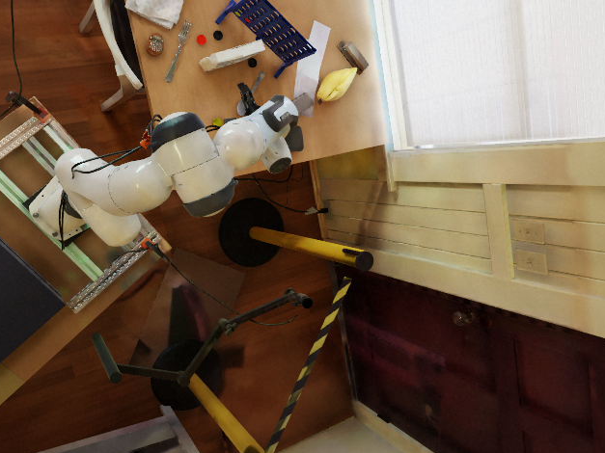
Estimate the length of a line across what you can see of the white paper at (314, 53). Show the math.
Physical span ≈ 25.6 cm
Opposite edges: (306, 92), (321, 24)
Span in the image = sqrt((321 - 306)^2 + (92 - 24)^2) = 70 px
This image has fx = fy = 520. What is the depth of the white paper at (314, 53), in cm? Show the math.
Depth = focal length * physical span / span in the image = 520 * 25.6 / 70 = 190.2 cm
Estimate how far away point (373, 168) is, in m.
2.312
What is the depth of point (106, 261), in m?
1.651
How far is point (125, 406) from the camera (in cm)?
244.5
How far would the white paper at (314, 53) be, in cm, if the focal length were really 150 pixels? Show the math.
Depth = focal length * physical span / span in the image = 150 * 25.6 / 70 = 54.9 cm
